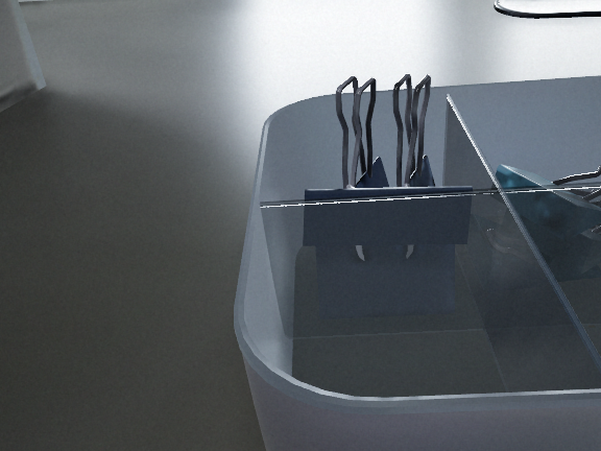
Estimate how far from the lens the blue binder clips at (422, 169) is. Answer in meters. About 0.161m
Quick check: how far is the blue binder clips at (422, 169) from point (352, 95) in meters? About 0.028m
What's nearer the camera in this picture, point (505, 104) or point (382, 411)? Point (382, 411)
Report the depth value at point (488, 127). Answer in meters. About 0.168m
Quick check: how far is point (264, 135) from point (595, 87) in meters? About 0.092m
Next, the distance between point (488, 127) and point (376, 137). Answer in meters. About 0.032m
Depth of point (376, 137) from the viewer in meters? About 0.170m
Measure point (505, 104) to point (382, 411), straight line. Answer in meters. About 0.117m
